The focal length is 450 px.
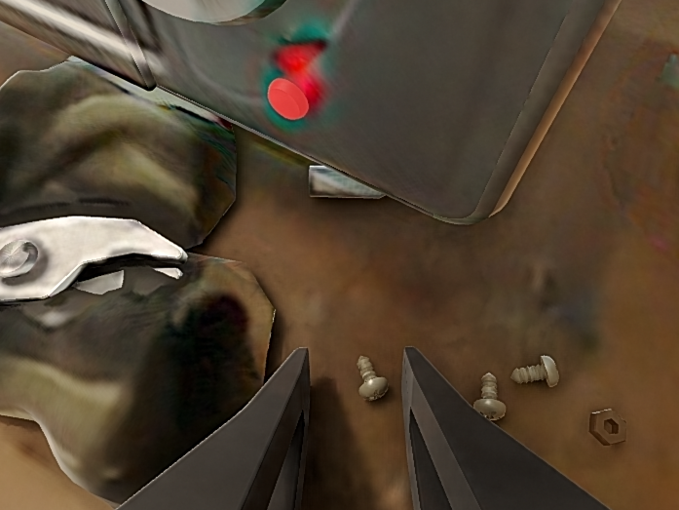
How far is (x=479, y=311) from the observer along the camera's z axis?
0.128 metres

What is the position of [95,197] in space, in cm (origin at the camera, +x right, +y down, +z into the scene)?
(-7.0, -1.7, 13.1)

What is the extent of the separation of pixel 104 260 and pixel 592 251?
13.9cm

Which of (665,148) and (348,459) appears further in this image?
(665,148)

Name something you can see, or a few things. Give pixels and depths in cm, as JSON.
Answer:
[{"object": "grey handled pliers", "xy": [26, 251], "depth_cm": 11.7}, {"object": "loose screw", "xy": [369, 377], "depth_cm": 11.7}]

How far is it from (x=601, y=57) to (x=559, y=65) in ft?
0.453

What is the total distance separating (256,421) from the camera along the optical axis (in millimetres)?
75

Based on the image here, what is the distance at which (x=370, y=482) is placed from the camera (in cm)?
11.2

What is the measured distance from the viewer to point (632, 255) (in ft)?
0.436

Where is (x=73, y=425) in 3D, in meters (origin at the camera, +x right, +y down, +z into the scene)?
(-0.054, 0.034, 0.096)

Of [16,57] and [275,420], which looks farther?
[16,57]

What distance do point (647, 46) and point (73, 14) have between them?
197 millimetres

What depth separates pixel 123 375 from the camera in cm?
9.9

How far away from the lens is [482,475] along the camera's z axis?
6.0 cm

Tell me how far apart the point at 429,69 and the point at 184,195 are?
0.090 meters

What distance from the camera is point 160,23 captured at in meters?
0.099

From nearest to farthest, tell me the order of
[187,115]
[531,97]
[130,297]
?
[531,97], [130,297], [187,115]

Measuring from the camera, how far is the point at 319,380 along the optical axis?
4.80 inches
